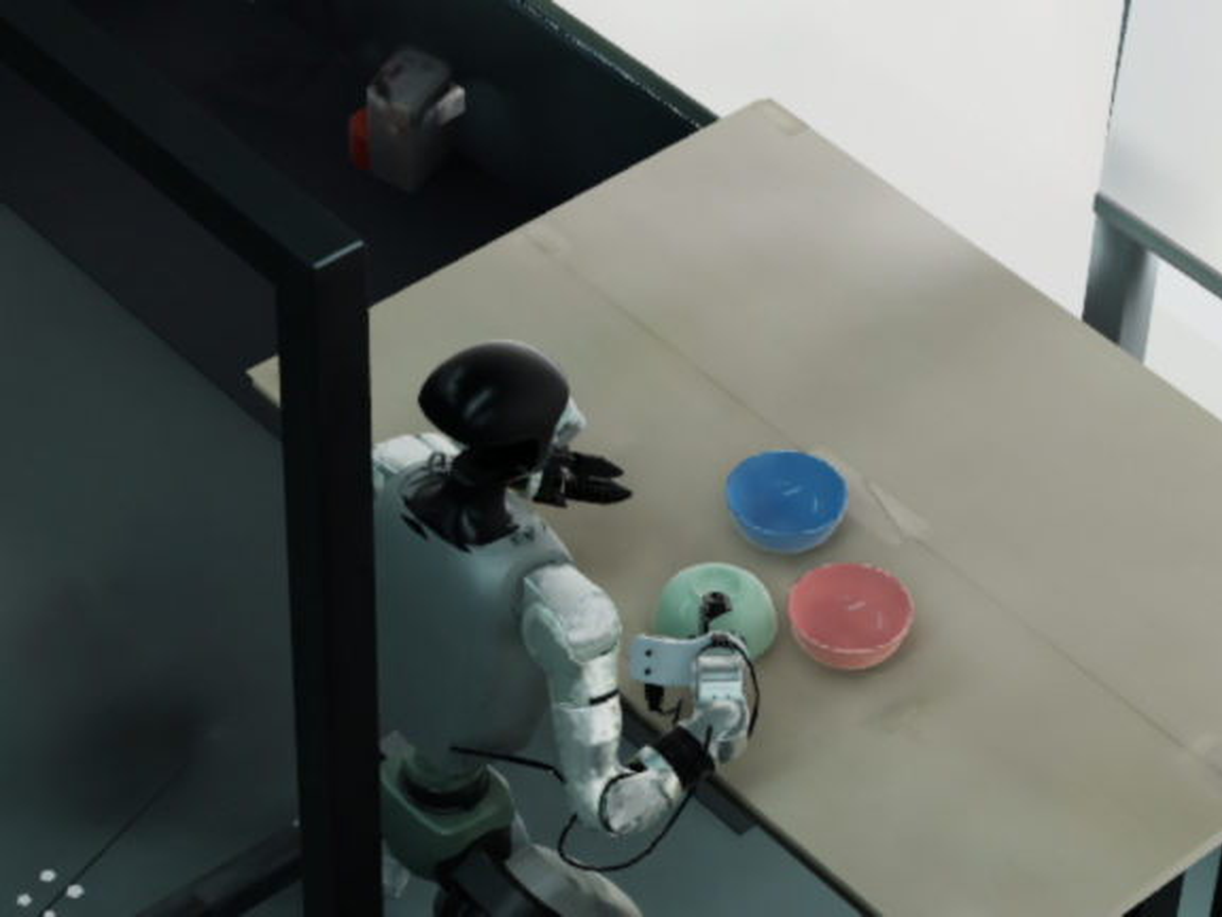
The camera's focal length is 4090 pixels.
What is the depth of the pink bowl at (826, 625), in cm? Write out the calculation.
Real span ~ 13.2 cm
Edges: (787, 615), (911, 615)
Apparent span = 911 - 787 = 124 px
Distance = focal length * real span / apparent span = 4090 * 13.2 / 124 = 435.4 cm
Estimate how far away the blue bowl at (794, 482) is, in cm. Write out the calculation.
Real span ~ 12.9 cm
Edges: (728, 500), (846, 500)
Apparent span = 846 - 728 = 118 px
Distance = focal length * real span / apparent span = 4090 * 12.9 / 118 = 447.1 cm
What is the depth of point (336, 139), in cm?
614.9
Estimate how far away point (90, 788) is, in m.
5.19
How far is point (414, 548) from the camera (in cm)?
402.5
